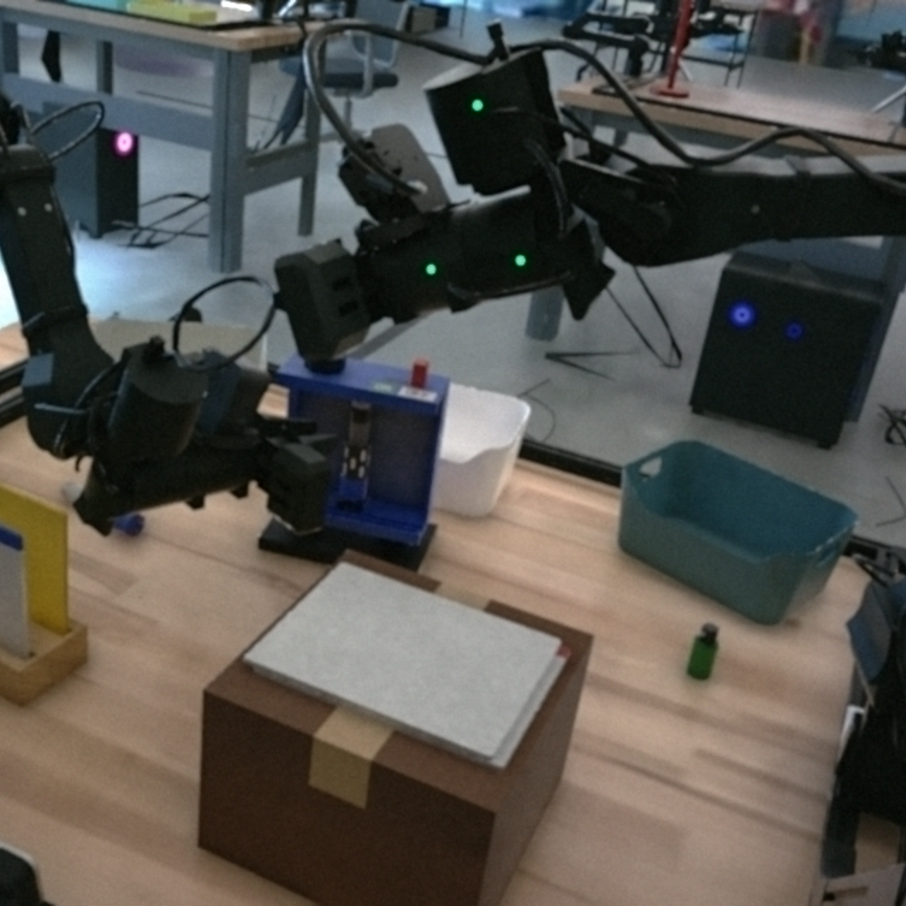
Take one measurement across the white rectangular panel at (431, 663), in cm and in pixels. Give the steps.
Real size ≈ 16.0 cm
Opposite edges: (294, 608), (527, 702)
Size in pixels = √((527 − 294)² + (702 − 608)²) = 251 px
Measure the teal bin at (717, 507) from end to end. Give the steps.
Real size ≈ 20.7 cm
Opposite edges: (623, 475), (829, 578)
Size in pixels = √((829 − 623)² + (578 − 475)²) = 230 px
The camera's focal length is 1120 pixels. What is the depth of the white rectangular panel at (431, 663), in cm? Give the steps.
Depth = focal length × real size ÷ size in pixels = 1120 × 16.0 ÷ 251 = 71.4 cm
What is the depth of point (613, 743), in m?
0.836
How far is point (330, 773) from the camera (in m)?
0.629
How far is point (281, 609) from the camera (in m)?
0.941
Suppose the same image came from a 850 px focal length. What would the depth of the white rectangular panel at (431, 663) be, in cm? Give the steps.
Depth = focal length × real size ÷ size in pixels = 850 × 16.0 ÷ 251 = 54.2 cm
